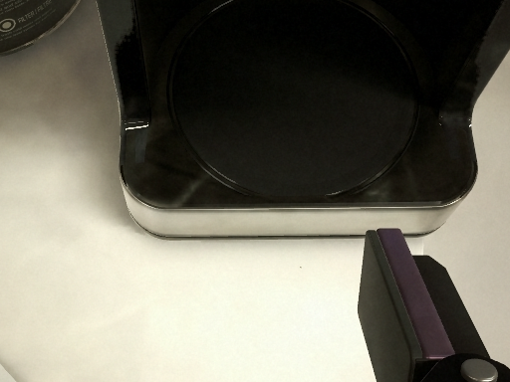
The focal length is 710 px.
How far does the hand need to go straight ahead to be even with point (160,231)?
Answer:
Approx. 22.7 centimetres
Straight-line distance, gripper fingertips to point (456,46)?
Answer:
Approx. 28.5 centimetres
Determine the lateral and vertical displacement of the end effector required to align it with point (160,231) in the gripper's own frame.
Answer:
1.8 centimetres to the left, 12.4 centimetres down
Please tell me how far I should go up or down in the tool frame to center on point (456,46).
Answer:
1.9 centimetres down
